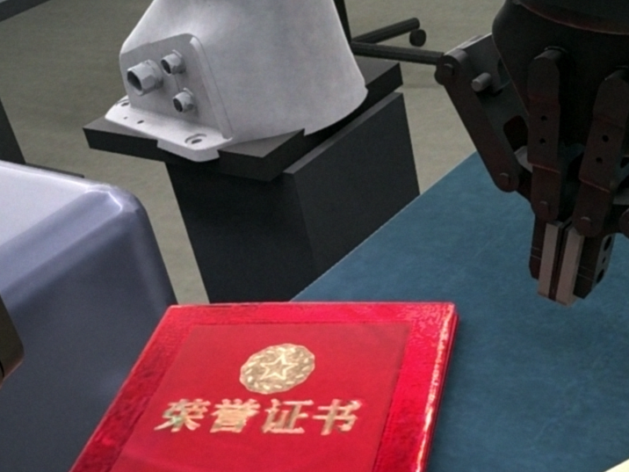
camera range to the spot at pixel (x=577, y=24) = 11 in
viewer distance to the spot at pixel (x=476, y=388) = 17 in
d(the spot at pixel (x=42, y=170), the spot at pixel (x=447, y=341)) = 14 in
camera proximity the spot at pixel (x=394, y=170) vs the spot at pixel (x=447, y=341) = the spot at pixel (x=447, y=341)
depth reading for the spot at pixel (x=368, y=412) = 16 in
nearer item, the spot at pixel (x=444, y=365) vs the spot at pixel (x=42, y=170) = the spot at pixel (x=444, y=365)
